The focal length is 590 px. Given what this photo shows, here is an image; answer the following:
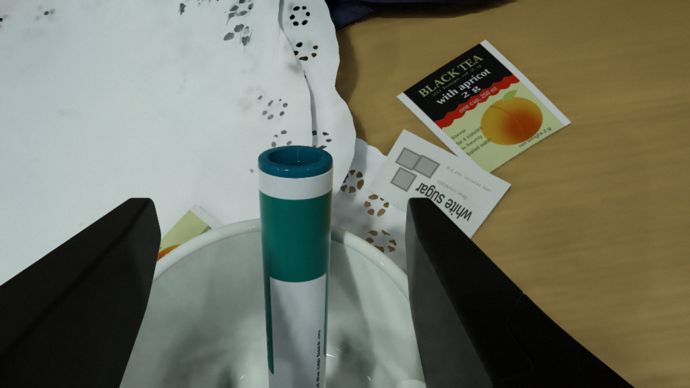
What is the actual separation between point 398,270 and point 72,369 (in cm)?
9.2

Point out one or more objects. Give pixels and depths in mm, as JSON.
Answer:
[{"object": "marker", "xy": [286, 271], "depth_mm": 152}, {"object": "tea packet", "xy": [503, 102], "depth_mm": 287}]

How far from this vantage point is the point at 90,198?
27.7cm

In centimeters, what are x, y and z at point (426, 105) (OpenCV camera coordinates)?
(4.1, -4.4, 29.2)

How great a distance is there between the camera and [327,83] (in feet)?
0.916

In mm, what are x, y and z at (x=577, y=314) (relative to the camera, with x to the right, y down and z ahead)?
(94, 49, 237)

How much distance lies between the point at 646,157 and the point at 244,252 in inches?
7.66

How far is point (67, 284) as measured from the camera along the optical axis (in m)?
0.084

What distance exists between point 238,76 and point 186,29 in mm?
49

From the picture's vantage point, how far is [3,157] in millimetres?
293

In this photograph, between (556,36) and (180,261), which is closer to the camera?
(180,261)

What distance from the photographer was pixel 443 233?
0.098 m

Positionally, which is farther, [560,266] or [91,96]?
[91,96]

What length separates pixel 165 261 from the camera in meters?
0.167

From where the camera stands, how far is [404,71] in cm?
30.6

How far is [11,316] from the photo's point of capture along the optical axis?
0.077 m

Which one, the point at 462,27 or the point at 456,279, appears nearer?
the point at 456,279
